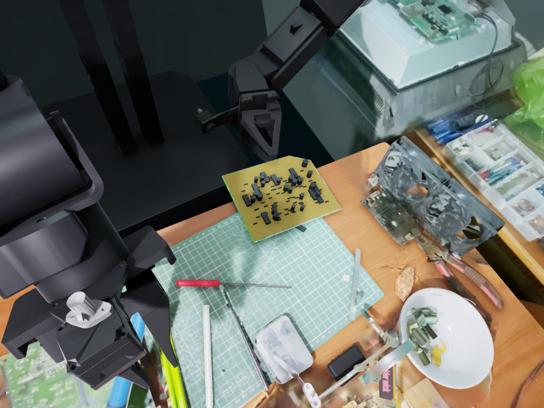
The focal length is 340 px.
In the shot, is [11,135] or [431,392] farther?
[431,392]

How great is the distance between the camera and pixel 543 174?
0.810m

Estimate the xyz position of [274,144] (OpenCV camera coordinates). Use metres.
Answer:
(0.004, -0.096, 0.547)

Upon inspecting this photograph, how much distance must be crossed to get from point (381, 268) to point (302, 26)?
1.483 ft

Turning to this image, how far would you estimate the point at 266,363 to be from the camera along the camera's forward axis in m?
0.402

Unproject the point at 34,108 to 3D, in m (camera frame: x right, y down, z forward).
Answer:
(-0.130, -0.053, 0.185)

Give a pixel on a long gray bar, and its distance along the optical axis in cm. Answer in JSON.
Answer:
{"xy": [355, 278], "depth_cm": 47.2}

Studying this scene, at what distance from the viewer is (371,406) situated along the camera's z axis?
1.291ft

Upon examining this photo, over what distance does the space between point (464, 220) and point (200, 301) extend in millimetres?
378

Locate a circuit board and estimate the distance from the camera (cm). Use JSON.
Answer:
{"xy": [271, 196], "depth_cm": 52.0}

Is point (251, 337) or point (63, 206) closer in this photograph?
point (63, 206)

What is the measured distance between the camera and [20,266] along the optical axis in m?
0.183

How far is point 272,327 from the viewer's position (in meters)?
0.417

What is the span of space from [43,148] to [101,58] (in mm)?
808

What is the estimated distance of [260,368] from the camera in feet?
1.325

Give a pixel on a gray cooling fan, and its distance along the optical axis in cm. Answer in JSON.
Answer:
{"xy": [440, 220], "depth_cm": 49.5}

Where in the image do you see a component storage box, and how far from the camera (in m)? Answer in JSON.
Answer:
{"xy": [496, 154], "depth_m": 0.822}

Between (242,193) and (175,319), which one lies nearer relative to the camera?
(175,319)

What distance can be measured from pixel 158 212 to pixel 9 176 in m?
0.906

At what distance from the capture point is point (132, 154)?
1.152 metres

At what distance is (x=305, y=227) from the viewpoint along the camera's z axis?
1.666ft
